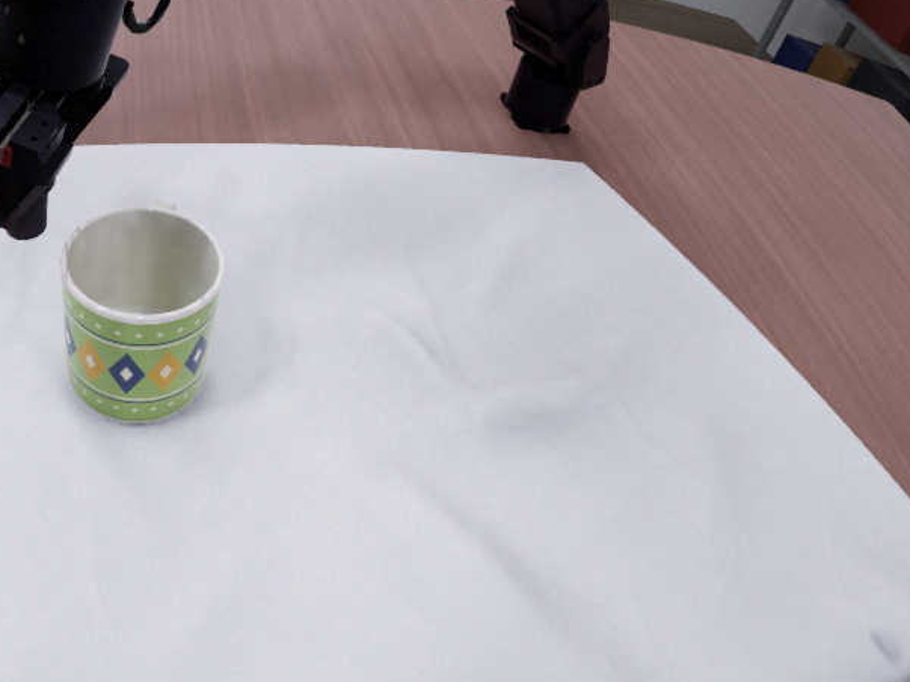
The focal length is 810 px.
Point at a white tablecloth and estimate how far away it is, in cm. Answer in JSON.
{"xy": [527, 479], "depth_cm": 45.5}
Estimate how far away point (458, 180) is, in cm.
61.2
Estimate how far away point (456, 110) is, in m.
0.682
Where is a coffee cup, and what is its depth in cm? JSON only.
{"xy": [138, 291], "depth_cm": 43.3}
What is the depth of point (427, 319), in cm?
50.6
